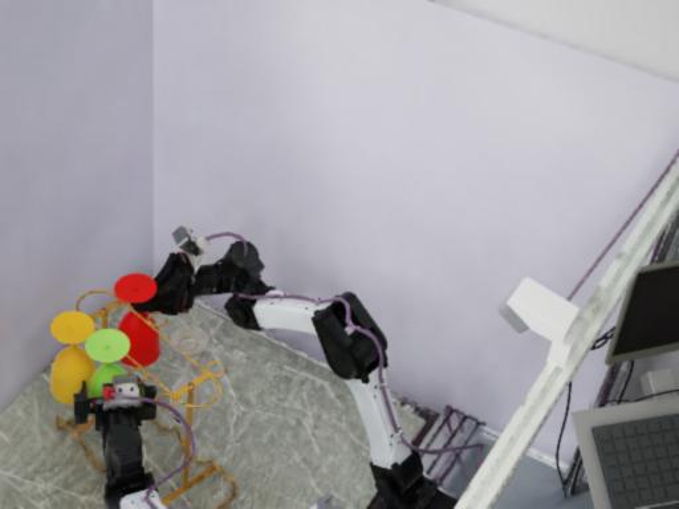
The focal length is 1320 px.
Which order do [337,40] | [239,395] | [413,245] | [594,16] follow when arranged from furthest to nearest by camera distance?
[239,395]
[413,245]
[337,40]
[594,16]

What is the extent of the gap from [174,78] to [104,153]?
0.636ft

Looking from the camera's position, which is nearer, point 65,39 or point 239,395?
point 65,39

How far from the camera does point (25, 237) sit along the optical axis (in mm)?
2368

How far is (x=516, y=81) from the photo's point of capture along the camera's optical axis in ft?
7.134

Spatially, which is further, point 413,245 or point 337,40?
point 413,245

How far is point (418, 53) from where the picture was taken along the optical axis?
2222 millimetres

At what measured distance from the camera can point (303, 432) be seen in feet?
8.519

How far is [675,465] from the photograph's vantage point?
2.213 meters

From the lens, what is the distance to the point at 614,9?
6.827 ft

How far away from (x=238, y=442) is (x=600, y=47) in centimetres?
103.0

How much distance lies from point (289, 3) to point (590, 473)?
948 mm

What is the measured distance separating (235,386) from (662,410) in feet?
2.837

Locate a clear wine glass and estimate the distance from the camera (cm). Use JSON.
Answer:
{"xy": [195, 337], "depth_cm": 229.8}

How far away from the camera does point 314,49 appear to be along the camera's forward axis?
91.02 inches

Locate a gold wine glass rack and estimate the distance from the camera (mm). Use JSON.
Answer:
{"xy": [210, 374], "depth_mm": 2248}

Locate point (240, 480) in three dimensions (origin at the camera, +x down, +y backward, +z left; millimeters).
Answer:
(429, -2502, 187)

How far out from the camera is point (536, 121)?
220.1 cm

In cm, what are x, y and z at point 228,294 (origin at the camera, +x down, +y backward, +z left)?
(8.7, -282.2, 23.7)
